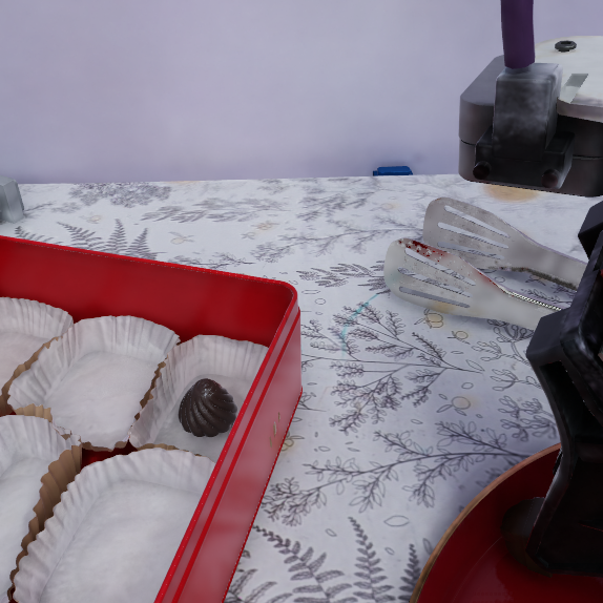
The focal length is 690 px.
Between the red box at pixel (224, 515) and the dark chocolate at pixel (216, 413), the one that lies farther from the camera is the dark chocolate.
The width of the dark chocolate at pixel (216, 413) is 0.027m.
